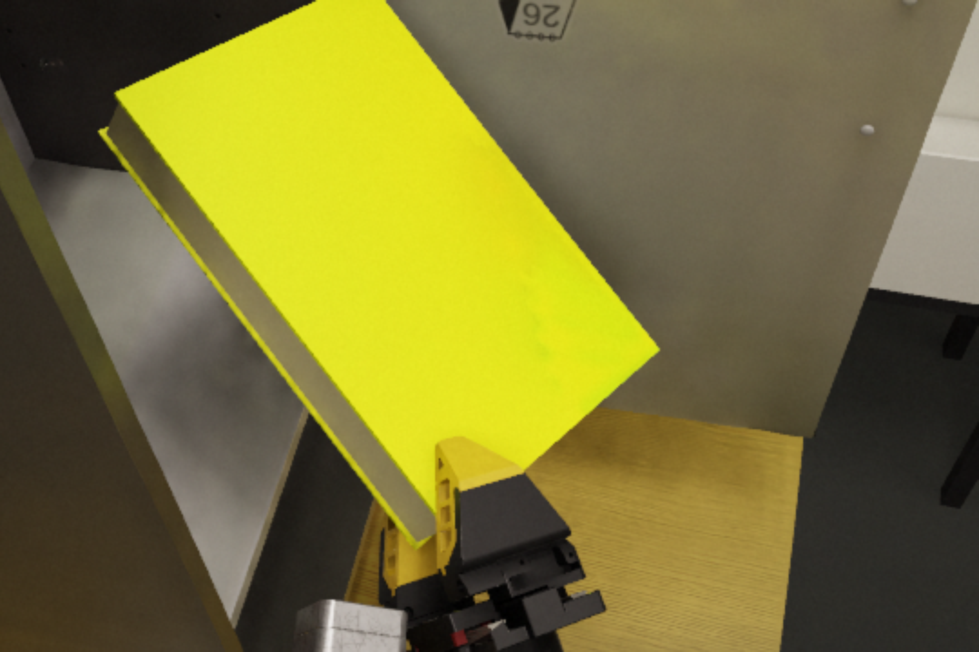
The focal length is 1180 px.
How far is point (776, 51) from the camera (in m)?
0.69
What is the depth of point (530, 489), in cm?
54.4
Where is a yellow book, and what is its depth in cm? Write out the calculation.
Location: (319, 124)
Endpoints: (226, 41), (540, 454)
Apparent size = sqrt((540 - 226)^2 + (454 - 41)^2) = 519 px
Actual size: about 26.3 cm
Depth = focal length * actual size / apparent size = 1180 * 26.3 / 519 = 59.8 cm
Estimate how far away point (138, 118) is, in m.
0.57
